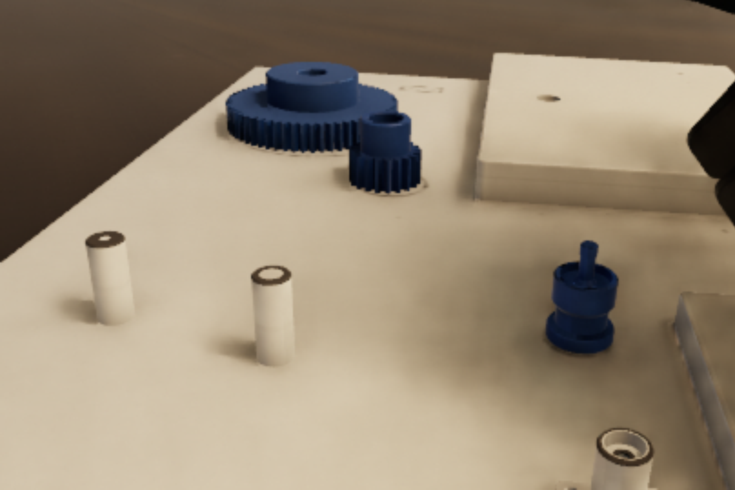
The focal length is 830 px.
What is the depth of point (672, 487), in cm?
13.9
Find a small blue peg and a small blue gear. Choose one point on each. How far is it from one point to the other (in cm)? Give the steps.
Small blue peg: at (586, 286), depth ≈ 17.3 cm
Small blue gear: at (393, 148), depth ≈ 25.1 cm
Difference in the image plane ≈ 5.9 cm
Depth difference = 25.1 - 17.3 = 7.8 cm
Total distance = sqrt(difference in the image plane^2 + depth difference^2) = sqrt(5.9^2 + 7.8^2) = 9.8 cm
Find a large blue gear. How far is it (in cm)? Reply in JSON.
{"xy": [273, 108], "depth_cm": 29.5}
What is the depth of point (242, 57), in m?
0.436
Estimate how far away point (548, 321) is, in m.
0.180
